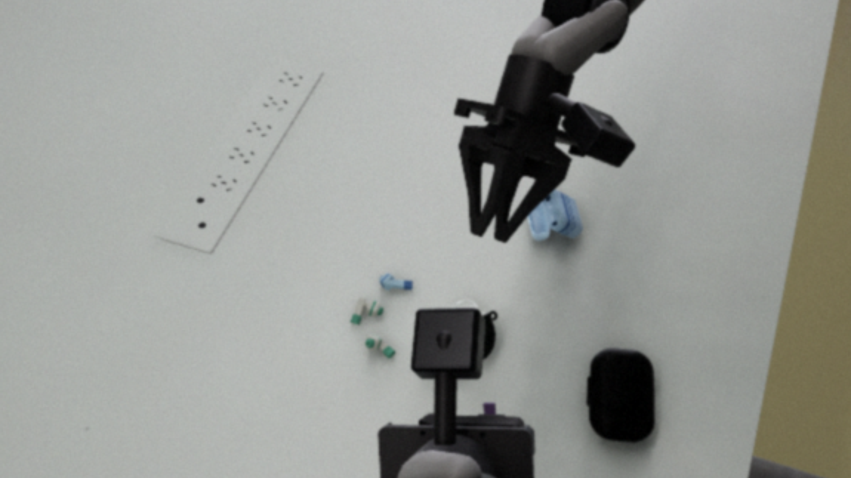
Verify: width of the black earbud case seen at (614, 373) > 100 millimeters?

No

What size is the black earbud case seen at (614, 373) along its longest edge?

91 millimeters

